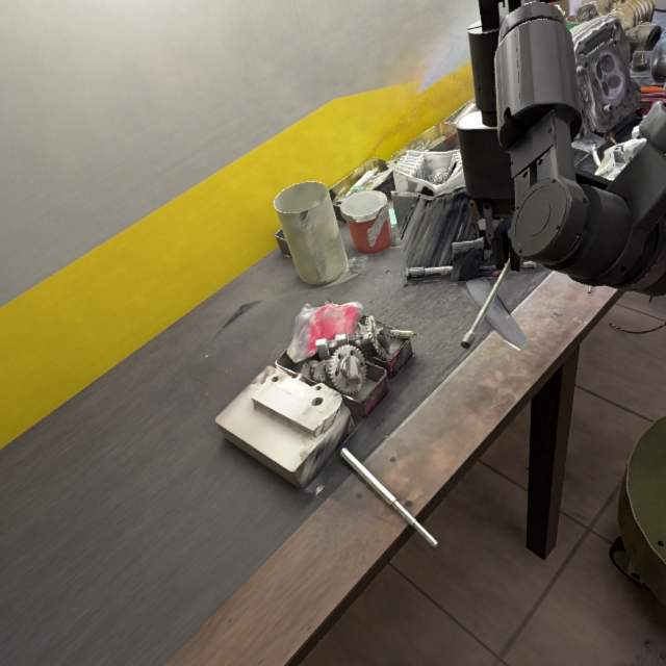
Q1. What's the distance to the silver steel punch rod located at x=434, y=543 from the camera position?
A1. 61.3 cm

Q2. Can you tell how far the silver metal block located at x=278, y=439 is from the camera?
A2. 72.4 cm

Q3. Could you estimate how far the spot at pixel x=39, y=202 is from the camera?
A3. 78.3 cm

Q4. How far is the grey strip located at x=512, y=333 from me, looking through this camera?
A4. 81.0 cm

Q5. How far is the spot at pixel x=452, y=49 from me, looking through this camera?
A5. 124.1 cm

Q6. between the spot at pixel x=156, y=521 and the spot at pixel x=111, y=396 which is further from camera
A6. the spot at pixel x=111, y=396

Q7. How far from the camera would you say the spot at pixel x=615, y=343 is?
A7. 201.6 cm

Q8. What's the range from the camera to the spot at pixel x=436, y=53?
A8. 121.2 cm

